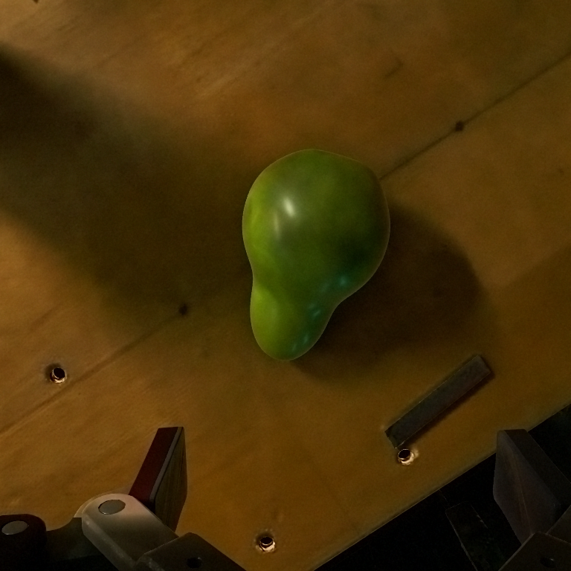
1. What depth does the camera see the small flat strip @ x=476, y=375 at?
Close to 12.7 in.
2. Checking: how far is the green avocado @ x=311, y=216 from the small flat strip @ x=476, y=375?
Looks like 4.9 in.
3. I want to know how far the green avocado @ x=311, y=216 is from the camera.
I'd estimate 10.2 in.
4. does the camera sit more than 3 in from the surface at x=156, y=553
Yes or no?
yes
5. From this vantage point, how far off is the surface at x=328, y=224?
Its depth is about 10.2 in.
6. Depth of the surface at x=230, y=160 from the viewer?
Depth: 12.6 in.
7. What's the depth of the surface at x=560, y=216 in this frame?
Its depth is about 12.7 in.
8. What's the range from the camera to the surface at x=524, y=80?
Roughly 12.6 in from the viewpoint.
